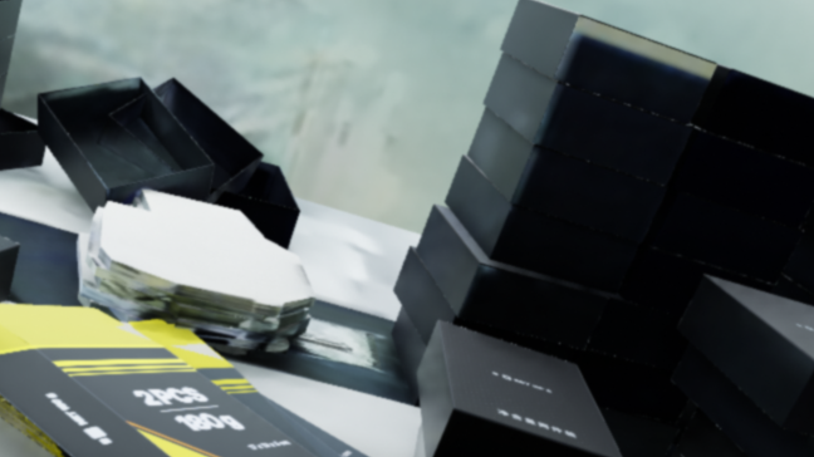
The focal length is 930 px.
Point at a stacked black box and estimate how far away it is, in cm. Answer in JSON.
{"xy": [789, 123], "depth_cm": 78.7}
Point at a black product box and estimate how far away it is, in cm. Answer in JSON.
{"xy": [784, 342], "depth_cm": 67.6}
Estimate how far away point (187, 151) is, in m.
1.081
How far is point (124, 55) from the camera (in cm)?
132.3
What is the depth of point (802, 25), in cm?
137.0
